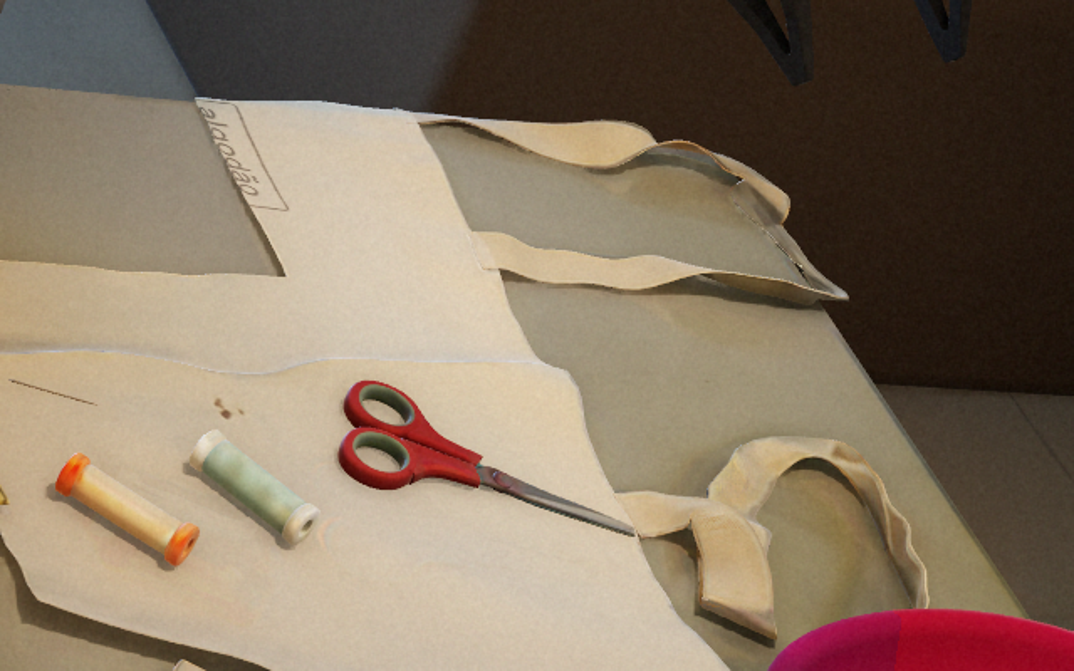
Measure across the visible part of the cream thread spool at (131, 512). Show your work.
Actual size ≈ 6.0 cm
Opposite edges: (62, 468), (191, 550)
Size in the image = √((191 - 62)² + (550 - 468)²) = 153 px
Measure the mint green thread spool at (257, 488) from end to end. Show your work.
Actual size ≈ 5.8 cm
Opposite edges: (198, 442), (311, 531)
Size in the image = √((311 - 198)² + (531 - 442)²) = 144 px
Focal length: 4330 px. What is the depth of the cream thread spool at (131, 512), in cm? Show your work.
Distance from the camera = focal length · actual size / size in the image = 4330 · 6.0 / 153 = 169.8 cm
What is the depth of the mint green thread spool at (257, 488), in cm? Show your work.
Distance from the camera = focal length · actual size / size in the image = 4330 · 5.8 / 144 = 174.4 cm
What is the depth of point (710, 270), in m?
2.007
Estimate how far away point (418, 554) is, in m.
1.764
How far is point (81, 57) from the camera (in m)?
3.575
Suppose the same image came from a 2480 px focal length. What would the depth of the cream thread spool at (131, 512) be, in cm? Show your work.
Distance from the camera = focal length · actual size / size in the image = 2480 · 6.0 / 153 = 97.3 cm
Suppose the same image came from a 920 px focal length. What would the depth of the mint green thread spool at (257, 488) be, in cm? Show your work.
Distance from the camera = focal length · actual size / size in the image = 920 · 5.8 / 144 = 37.1 cm
